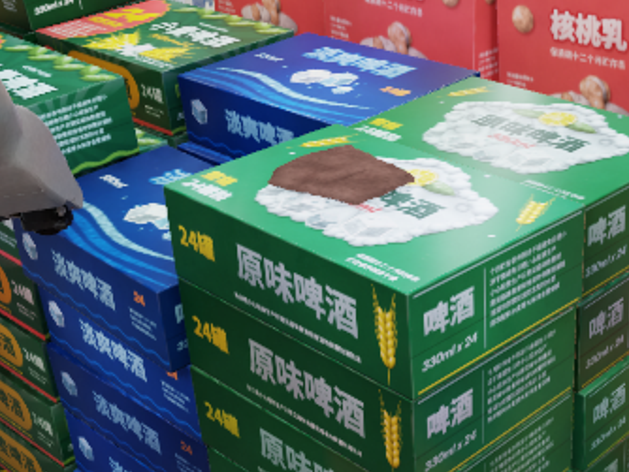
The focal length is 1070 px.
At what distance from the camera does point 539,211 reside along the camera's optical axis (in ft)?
3.722

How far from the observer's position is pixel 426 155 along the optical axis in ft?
4.283

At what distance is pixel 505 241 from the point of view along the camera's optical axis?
107.6cm

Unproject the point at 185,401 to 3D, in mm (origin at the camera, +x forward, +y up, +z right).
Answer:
(1437, -218, -168)

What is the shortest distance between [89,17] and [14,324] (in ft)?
2.013

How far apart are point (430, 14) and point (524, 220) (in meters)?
0.703

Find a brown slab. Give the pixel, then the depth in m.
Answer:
(353, 185), 1.212 m

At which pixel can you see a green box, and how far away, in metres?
(466, 294), 1.050 metres

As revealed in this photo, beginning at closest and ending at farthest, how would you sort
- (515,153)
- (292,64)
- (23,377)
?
(515,153) → (292,64) → (23,377)

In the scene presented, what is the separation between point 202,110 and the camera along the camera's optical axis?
1714 mm

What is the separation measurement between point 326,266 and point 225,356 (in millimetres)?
285

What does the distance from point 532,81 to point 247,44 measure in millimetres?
485

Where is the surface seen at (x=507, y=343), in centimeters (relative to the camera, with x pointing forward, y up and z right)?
(112.2, -11.4, 20.4)

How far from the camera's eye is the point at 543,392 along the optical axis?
1206 mm

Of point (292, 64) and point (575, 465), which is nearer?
point (575, 465)

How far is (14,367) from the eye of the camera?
72.85 inches

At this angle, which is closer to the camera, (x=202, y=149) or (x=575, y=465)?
(x=575, y=465)

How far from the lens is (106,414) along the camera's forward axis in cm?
165.3

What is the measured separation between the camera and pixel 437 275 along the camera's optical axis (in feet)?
3.352
